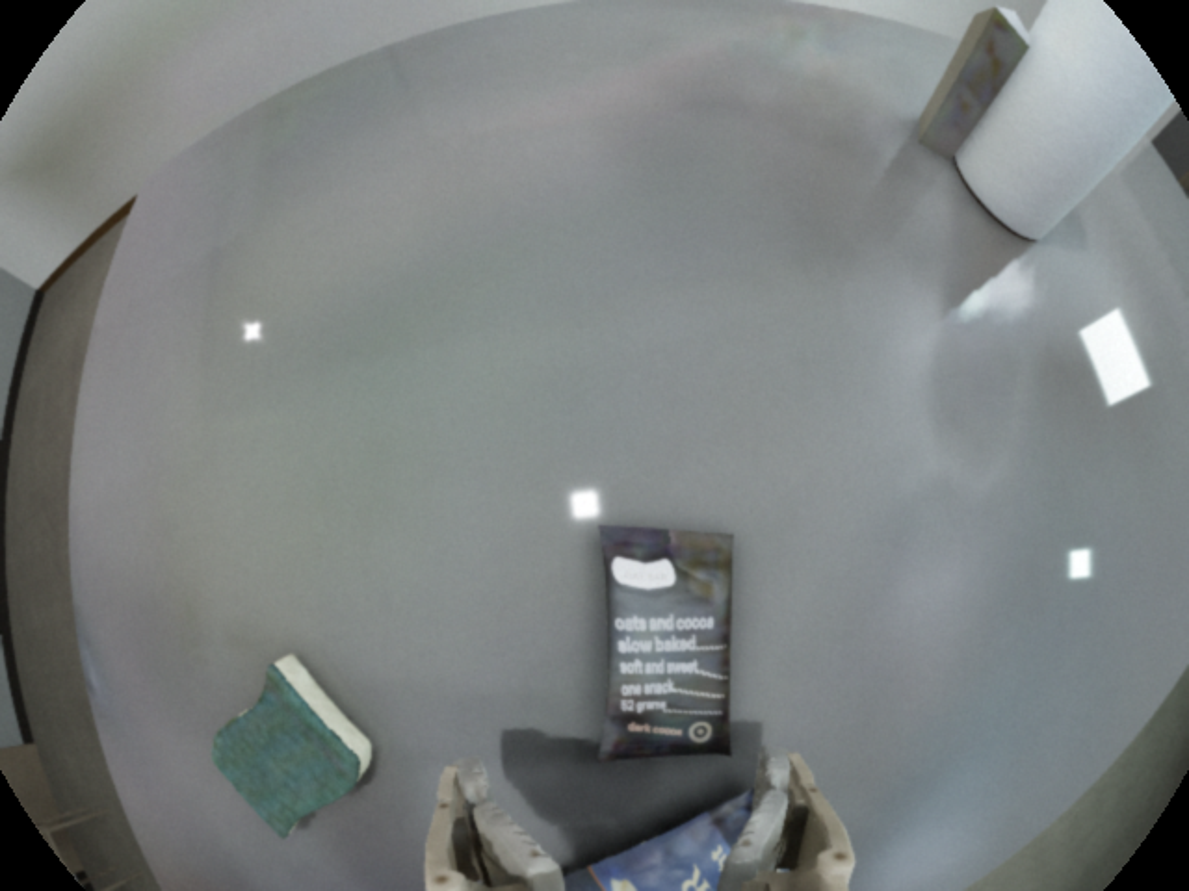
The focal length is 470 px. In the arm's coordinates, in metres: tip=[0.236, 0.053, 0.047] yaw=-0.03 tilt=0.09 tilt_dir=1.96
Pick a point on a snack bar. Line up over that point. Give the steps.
Snack bar: pixel (686, 715)
Where the gripper would land: (620, 739)
Offset right in the picture ≈ 0.032 m
Offset up in the picture ≈ 0.012 m
Picture right, in the arm's axes = (cos(yaw), sin(yaw)) = (cos(-0.03), sin(-0.03)) = (1.000, -0.030)
Picture up, in the arm's axes = (-sin(yaw), cos(yaw)) = (0.030, 1.000)
Move = offset right × picture right + offset up × picture up = 0.032 × (1.000, -0.030) + 0.012 × (0.030, 1.000) = (0.032, 0.011) m
Goal = tip + move = (0.236, 0.053) + (0.032, 0.011) = (0.268, 0.064) m
Length of the move = √(0.032² + 0.011²) = 0.034 m
Lined up already (within 0.02 m)? 0.034 ≥ 0.02, so no
